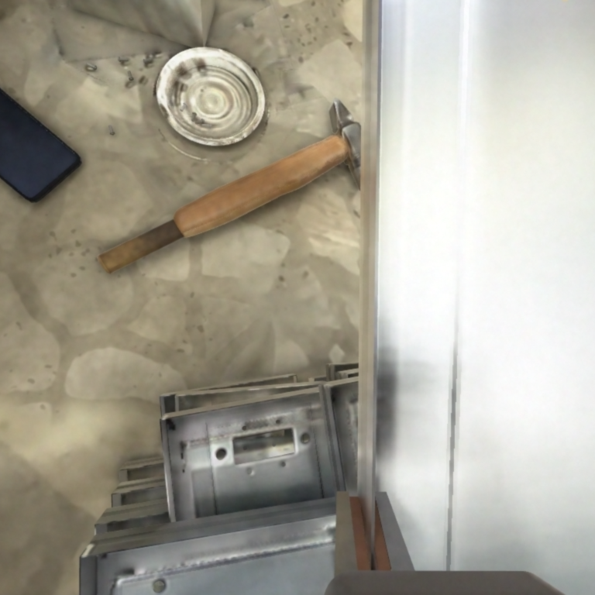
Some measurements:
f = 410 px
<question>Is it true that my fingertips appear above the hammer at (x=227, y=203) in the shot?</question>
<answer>no</answer>
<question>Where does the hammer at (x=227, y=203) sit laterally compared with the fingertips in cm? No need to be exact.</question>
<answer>12 centimetres left</answer>
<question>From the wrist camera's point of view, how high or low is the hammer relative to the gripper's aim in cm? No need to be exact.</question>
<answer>14 centimetres up</answer>
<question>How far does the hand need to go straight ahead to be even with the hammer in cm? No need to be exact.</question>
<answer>34 centimetres</answer>
